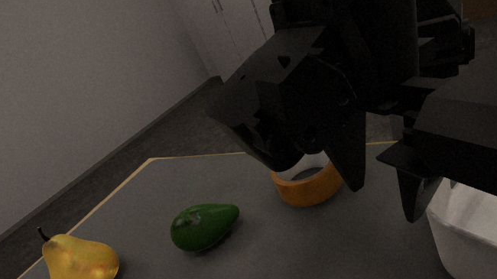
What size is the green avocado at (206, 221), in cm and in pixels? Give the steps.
Physical span ≈ 8.8 cm
Opposite edges: (173, 243), (233, 204)
Span in pixels = √((233 − 173)² + (243 − 204)²) = 72 px
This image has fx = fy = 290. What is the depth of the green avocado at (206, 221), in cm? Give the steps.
Depth = focal length × physical span / span in pixels = 290 × 8.8 / 72 = 35.4 cm
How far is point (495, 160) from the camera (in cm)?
9.1
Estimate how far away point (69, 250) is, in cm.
36.7
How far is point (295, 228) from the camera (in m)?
0.371
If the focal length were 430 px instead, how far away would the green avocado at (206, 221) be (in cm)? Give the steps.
Depth = focal length × physical span / span in pixels = 430 × 8.8 / 72 = 52.6 cm
